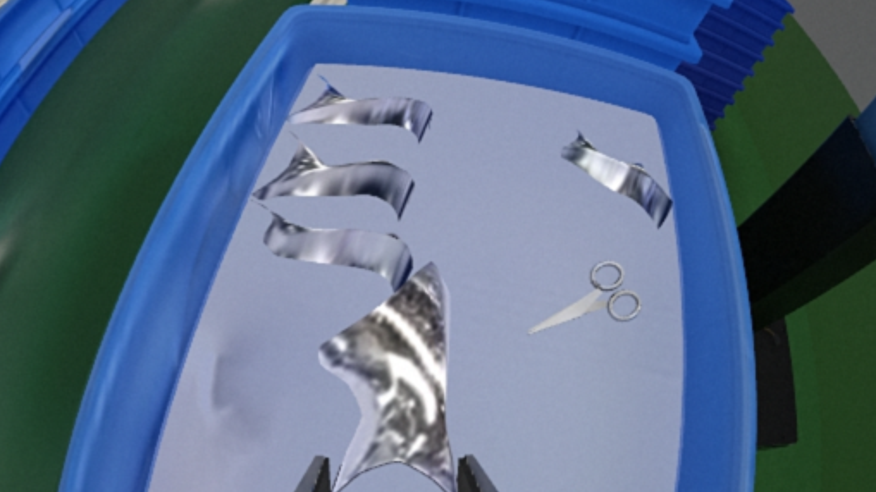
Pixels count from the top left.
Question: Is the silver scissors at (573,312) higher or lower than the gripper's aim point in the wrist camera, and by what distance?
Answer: 7.1 centimeters up.

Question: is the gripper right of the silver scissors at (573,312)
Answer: No.

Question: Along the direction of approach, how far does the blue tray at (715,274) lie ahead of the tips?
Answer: 5.6 centimeters.

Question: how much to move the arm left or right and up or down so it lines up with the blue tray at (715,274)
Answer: 22.2 centimeters right; 9.7 centimeters up.

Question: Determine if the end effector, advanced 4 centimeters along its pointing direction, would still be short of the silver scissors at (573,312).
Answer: Yes.

